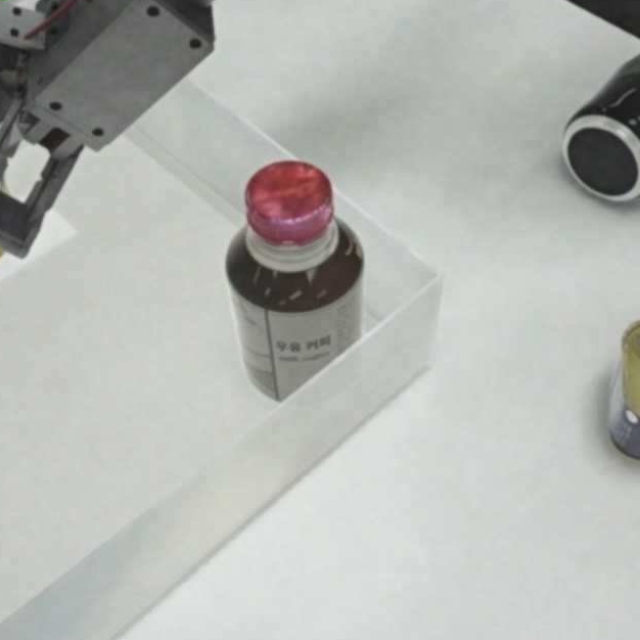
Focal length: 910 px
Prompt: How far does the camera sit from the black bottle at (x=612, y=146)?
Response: approximately 530 millimeters

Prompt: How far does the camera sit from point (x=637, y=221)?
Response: approximately 556 millimeters

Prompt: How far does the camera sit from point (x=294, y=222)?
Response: approximately 380 millimeters

